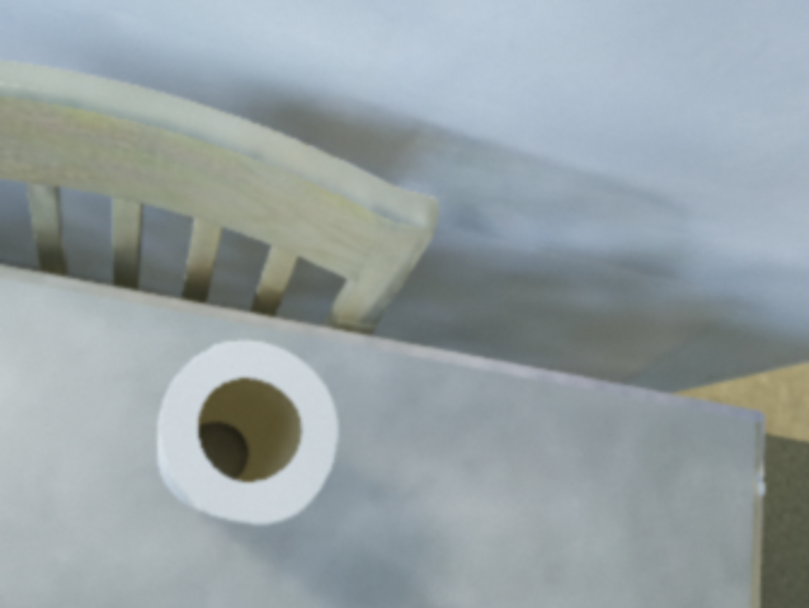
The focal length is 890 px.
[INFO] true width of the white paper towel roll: 0.081 meters
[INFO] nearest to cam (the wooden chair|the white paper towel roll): The white paper towel roll
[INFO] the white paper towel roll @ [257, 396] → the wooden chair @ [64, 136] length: 0.242 meters
